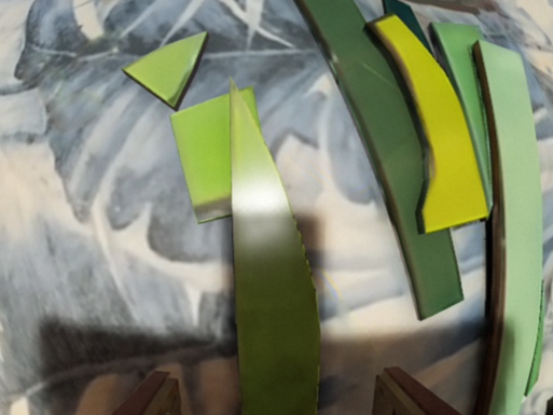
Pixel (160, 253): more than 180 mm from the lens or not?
No
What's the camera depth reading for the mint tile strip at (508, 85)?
Around 95 mm
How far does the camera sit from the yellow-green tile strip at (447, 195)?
Around 89 mm
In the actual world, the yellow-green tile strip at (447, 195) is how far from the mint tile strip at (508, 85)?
Around 53 mm
